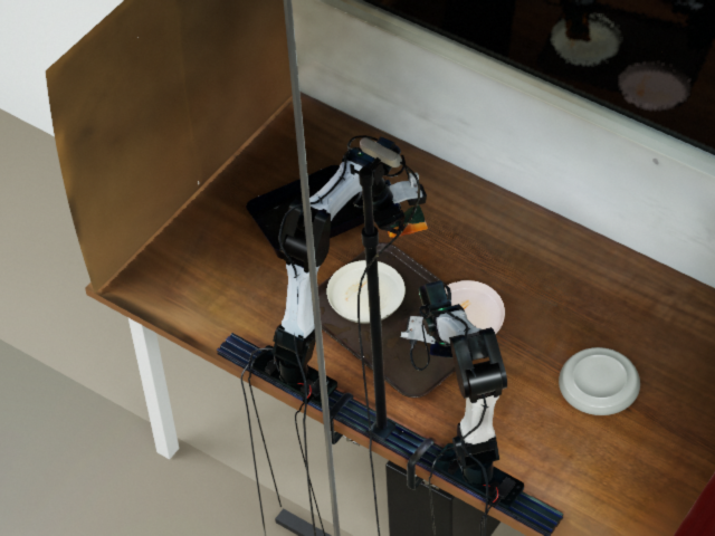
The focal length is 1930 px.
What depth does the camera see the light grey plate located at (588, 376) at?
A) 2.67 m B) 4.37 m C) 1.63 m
B
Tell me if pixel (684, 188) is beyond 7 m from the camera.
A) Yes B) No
B
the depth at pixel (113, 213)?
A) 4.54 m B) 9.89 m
A
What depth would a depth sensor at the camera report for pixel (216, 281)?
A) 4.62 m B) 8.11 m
A
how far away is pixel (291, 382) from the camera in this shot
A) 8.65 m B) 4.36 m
B
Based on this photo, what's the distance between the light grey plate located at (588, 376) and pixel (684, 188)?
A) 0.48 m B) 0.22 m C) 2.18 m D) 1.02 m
A
